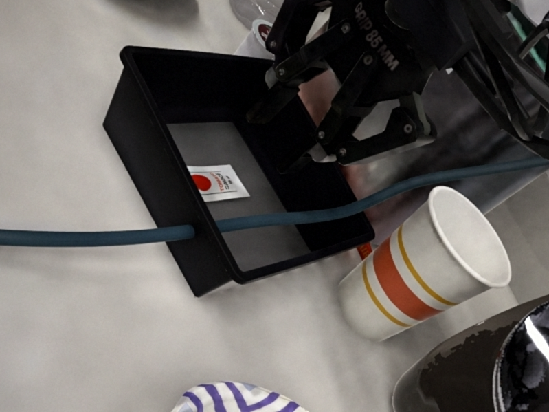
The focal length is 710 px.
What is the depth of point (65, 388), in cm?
35.4
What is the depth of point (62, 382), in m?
0.355
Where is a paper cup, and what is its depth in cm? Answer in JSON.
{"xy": [411, 284], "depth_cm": 50.9}
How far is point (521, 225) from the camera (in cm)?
80.3
